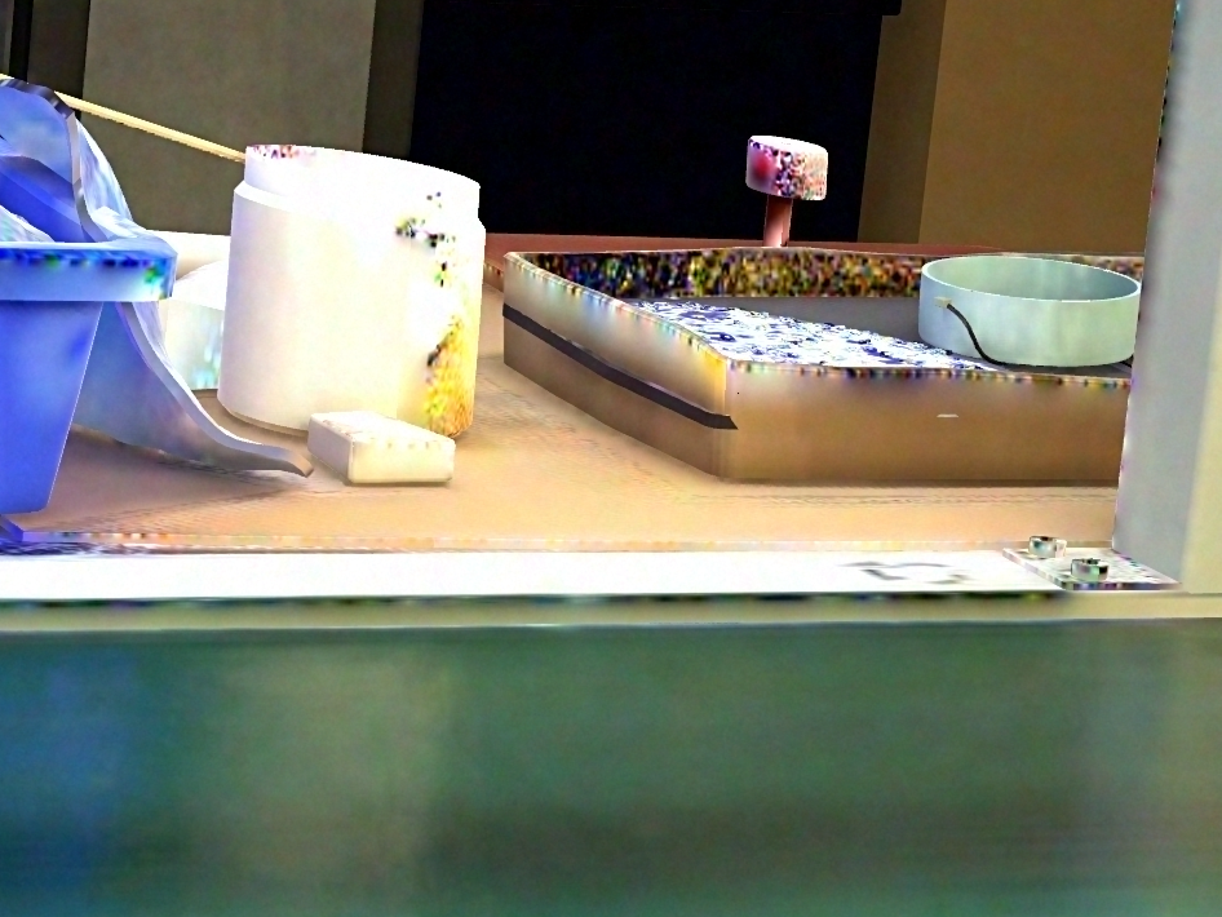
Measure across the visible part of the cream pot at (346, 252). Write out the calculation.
Real size ≈ 7.1 cm
Opposite edges: (227, 285), (480, 306)
Size in pixels = √((480 − 227)² + (306 − 285)²) = 254 px
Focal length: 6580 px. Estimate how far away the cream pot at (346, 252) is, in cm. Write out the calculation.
Depth = focal length × real size ÷ size in pixels = 6580 × 7.1 ÷ 254 = 183.9 cm
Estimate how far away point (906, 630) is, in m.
1.71
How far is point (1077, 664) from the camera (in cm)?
169.5
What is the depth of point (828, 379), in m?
1.82
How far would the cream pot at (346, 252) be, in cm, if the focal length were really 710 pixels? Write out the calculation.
Depth = focal length × real size ÷ size in pixels = 710 × 7.1 ÷ 254 = 19.8 cm
